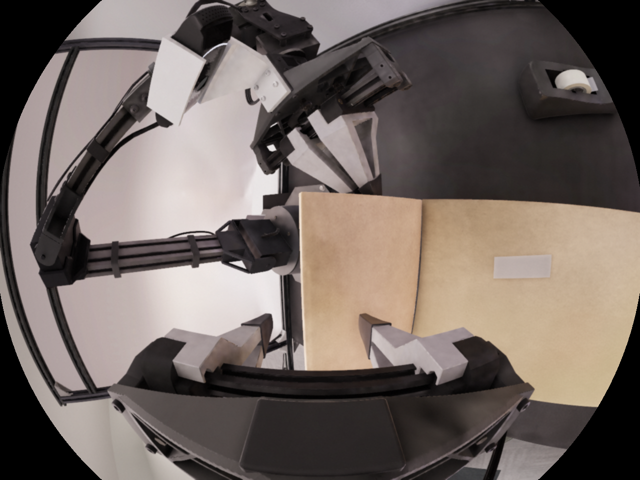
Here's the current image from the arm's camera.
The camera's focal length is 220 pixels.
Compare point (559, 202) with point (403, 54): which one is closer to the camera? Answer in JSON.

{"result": "point (559, 202)"}

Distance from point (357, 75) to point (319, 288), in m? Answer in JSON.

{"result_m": 0.171}

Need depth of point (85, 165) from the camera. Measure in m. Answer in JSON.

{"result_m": 0.112}

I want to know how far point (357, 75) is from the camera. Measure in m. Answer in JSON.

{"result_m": 0.148}

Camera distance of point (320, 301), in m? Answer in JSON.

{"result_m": 0.150}

